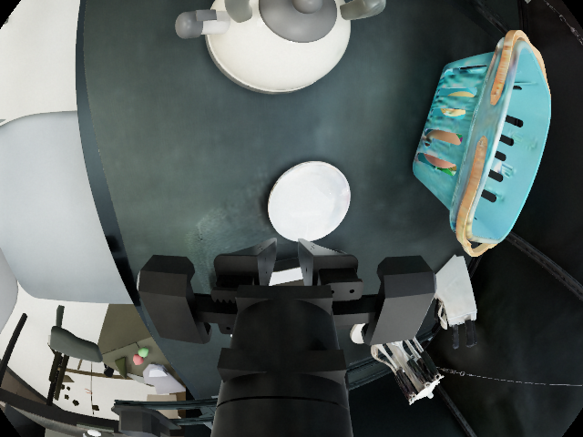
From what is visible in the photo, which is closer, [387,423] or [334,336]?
[334,336]

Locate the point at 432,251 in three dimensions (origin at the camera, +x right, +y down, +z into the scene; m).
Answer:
(0.277, 0.065, 0.413)

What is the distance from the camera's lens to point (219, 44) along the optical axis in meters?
0.142

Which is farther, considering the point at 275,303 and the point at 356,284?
the point at 356,284

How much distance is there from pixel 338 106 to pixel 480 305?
656mm

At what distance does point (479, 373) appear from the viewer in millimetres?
454

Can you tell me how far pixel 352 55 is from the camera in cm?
20.6

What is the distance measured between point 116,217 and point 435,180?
0.361m

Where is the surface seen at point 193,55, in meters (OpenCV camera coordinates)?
(-0.087, -0.145, 0.167)

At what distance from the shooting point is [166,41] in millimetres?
152

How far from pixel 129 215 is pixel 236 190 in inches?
4.77

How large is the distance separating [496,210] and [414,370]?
0.300 m

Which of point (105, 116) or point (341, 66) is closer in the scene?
point (105, 116)

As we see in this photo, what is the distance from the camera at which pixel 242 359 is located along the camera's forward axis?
3.11 inches

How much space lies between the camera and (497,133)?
14.8 centimetres

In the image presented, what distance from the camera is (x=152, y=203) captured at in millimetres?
219

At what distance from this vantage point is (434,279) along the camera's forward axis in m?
0.121
